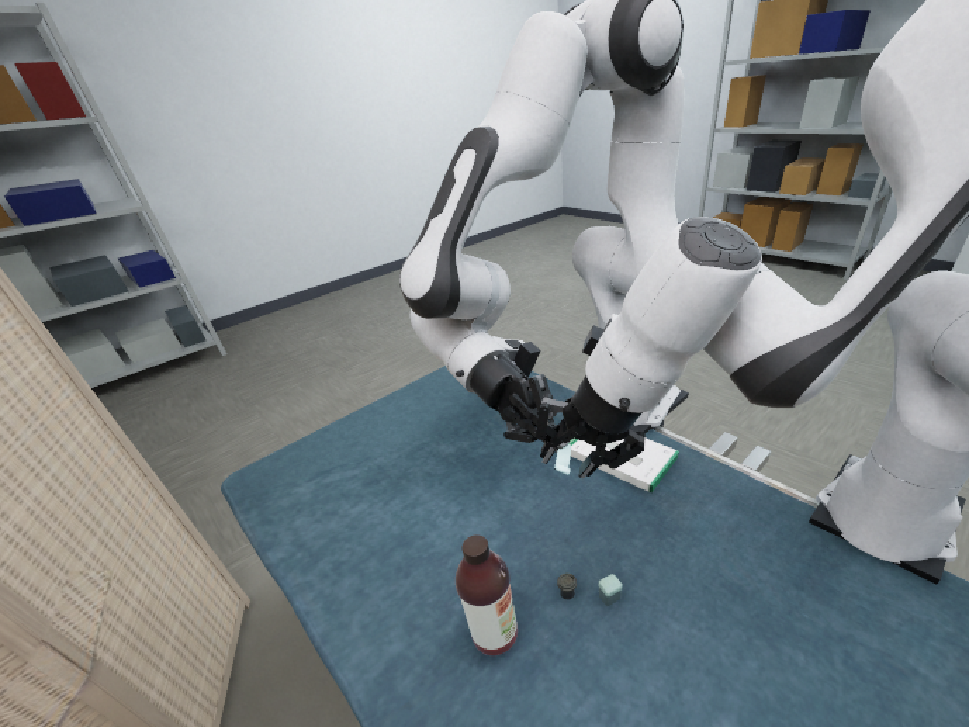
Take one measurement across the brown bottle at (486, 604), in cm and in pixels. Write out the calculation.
Real size ≈ 5.9 cm
Opposite edges: (464, 610), (511, 598)
Size in the image = √((511 - 464)² + (610 - 598)²) = 49 px
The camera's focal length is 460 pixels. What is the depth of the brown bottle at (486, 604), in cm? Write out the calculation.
Distance from the camera = focal length × real size / size in the image = 460 × 5.9 / 49 = 55.4 cm
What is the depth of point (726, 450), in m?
0.962
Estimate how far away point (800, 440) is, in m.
1.995
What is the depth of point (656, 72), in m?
0.590
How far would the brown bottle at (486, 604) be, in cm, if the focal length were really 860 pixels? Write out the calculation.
Distance from the camera = focal length × real size / size in the image = 860 × 5.9 / 49 = 103.6 cm
